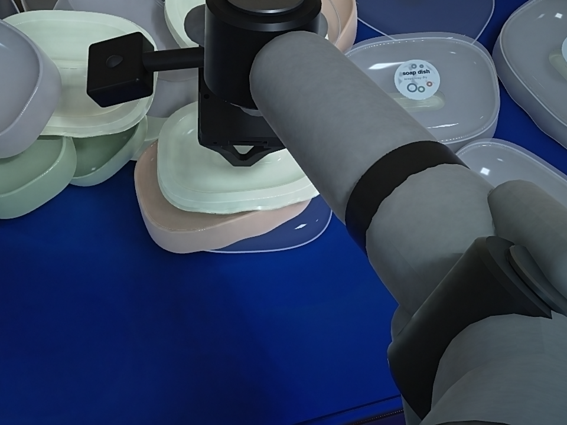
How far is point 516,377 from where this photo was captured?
0.38 meters

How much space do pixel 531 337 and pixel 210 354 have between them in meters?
0.55

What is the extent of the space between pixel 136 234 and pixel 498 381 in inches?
25.24

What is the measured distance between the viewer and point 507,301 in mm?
453

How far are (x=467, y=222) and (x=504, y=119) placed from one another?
1.646 ft

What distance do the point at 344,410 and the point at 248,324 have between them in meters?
0.10

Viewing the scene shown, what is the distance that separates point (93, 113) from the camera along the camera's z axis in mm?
938

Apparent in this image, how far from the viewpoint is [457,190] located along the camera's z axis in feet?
1.82

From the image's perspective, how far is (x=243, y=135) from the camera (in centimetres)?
84.2

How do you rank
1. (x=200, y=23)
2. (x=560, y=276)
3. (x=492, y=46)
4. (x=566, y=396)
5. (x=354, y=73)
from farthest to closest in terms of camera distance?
(x=492, y=46) > (x=200, y=23) > (x=354, y=73) > (x=560, y=276) > (x=566, y=396)

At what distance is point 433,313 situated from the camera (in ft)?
1.57

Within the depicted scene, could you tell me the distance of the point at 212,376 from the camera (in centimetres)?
94.3

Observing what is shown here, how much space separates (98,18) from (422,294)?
0.49m

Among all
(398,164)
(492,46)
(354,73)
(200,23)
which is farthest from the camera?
(492,46)

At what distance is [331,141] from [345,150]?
12 mm

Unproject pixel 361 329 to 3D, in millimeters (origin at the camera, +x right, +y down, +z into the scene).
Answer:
(59, 89, 957)

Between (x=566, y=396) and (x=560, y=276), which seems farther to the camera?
(x=560, y=276)

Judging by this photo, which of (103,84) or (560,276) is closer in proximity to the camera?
(560,276)

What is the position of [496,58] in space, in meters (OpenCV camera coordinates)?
(0.175, -0.127, 1.031)

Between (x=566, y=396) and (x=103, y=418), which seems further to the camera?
(x=103, y=418)

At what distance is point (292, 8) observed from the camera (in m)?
0.67

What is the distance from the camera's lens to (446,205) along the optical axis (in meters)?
0.55

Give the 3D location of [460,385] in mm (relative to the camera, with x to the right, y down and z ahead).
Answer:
(55, 54, 390)
